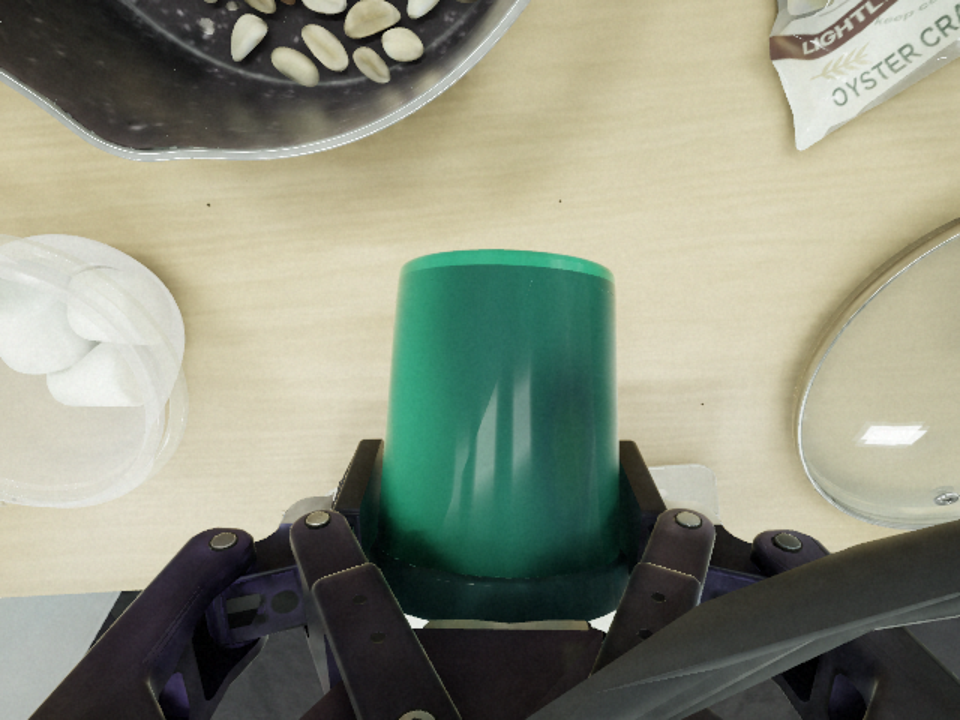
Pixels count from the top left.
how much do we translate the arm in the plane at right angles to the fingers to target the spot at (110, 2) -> left by 119 mm, then up by 130 mm
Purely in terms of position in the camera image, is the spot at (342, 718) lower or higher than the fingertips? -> lower
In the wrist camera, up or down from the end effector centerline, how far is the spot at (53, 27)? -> up by 117 mm
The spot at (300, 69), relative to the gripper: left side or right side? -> left
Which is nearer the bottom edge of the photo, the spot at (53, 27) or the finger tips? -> the finger tips
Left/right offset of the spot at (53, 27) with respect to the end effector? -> left by 116 mm
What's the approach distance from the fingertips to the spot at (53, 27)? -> 17 mm
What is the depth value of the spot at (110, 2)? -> 182 mm
